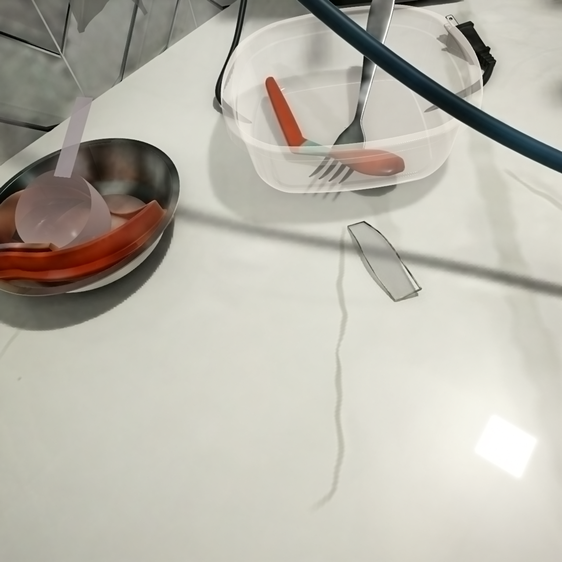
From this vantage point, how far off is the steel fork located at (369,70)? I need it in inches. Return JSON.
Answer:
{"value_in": 12.8}
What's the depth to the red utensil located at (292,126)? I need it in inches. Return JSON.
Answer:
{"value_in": 12.9}
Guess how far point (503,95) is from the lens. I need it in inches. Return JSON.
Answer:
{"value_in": 13.2}
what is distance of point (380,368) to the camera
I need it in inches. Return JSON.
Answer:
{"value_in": 8.8}
